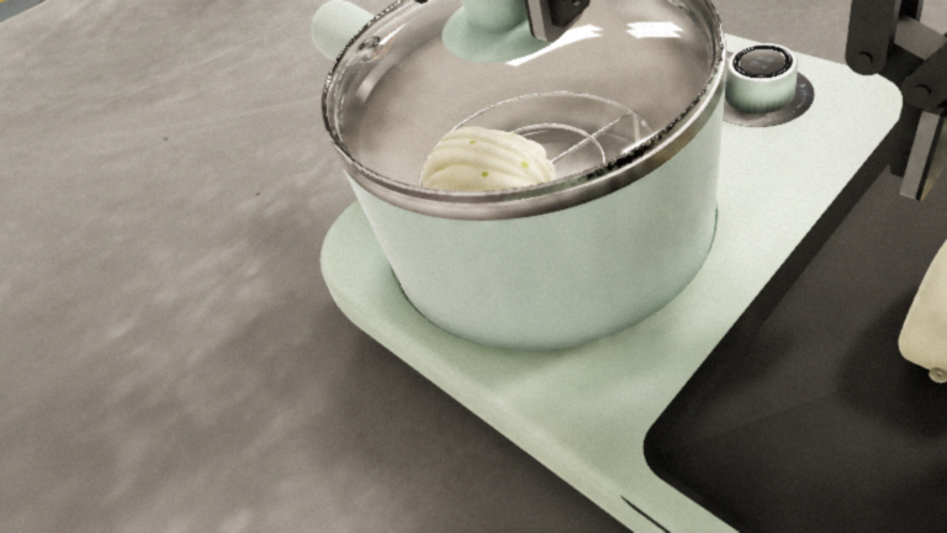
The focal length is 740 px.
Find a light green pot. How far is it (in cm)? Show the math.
Pixel: (560, 297)
Opposite edges: (391, 265), (718, 171)
Span in the image = sqrt((718 - 391)**2 + (265 - 171)**2) = 340 px
True span ~ 13.3 cm
Depth = focal length * true span / span in the image = 740 * 13.3 / 340 = 28.9 cm
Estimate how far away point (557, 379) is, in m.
0.293
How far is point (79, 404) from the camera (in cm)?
41.4
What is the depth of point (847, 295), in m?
0.302
